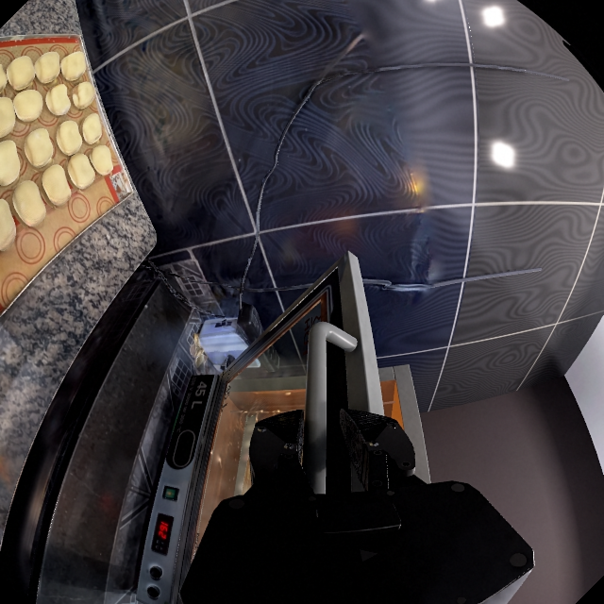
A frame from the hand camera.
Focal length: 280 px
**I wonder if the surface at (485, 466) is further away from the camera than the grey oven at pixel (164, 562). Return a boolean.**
True

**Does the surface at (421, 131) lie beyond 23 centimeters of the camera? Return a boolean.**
True

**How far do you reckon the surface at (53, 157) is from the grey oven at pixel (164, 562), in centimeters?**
64.5 centimeters

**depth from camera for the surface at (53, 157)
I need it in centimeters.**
25.1 centimeters

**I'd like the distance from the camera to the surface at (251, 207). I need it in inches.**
20.1 inches

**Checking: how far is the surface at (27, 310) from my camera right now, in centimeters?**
22.7 centimeters

